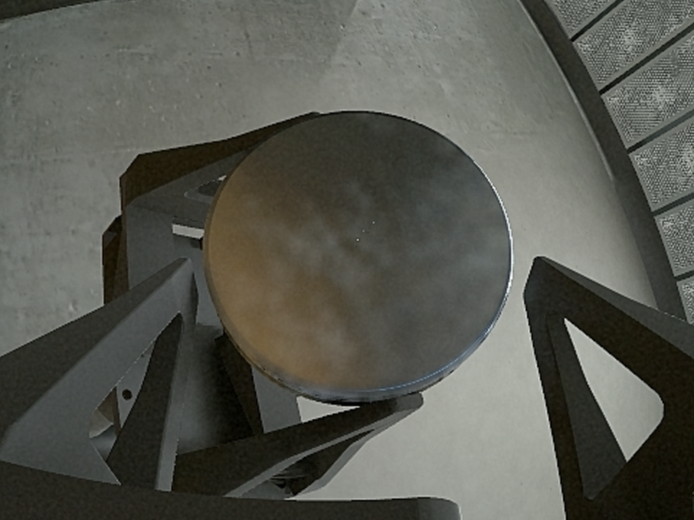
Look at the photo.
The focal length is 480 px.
distant one of the spot at pixel <88, 385>, the spot at pixel <415, 222>: the spot at pixel <415, 222>
the spot at pixel <65, 401> or the spot at pixel <193, 33> farther away: the spot at pixel <193, 33>
estimated depth of the spot at pixel <245, 332>: 111 millimetres
straight-line distance the spot at pixel <65, 401> to the spot at pixel <88, 385>: 7 millimetres
the spot at pixel <303, 111> ↔ the spot at pixel <472, 340> distance: 815 millimetres
